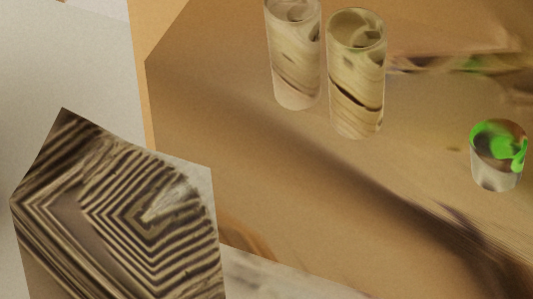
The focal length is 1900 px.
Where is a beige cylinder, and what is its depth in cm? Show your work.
Pixel: (301, 44)
Edges: (268, 47), (321, 47)
Apparent size = 321 - 268 = 53 px
True size ~ 8.5 cm
Distance from the camera = focal length * true size / apparent size = 1900 * 8.5 / 53 = 304.7 cm
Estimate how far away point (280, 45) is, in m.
3.037
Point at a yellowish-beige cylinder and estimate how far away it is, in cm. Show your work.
Pixel: (352, 108)
Edges: (356, 7), (356, 139)
Apparent size = 139 - 7 = 132 px
True size ~ 22.0 cm
Distance from the camera = focal length * true size / apparent size = 1900 * 22.0 / 132 = 316.7 cm
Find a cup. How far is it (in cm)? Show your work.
Pixel: (509, 147)
Edges: (498, 117), (498, 192)
Apparent size = 192 - 117 = 75 px
True size ~ 11.8 cm
Distance from the camera = focal length * true size / apparent size = 1900 * 11.8 / 75 = 298.9 cm
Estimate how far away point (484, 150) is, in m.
2.976
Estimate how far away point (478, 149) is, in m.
2.978
